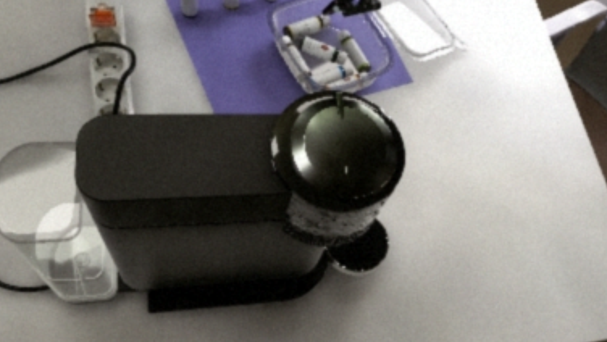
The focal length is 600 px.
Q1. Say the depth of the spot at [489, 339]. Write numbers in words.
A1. eight hundred eight millimetres

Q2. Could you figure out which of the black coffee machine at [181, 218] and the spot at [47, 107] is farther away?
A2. the spot at [47, 107]

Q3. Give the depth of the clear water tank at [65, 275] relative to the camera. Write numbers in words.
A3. six hundred fifty-seven millimetres

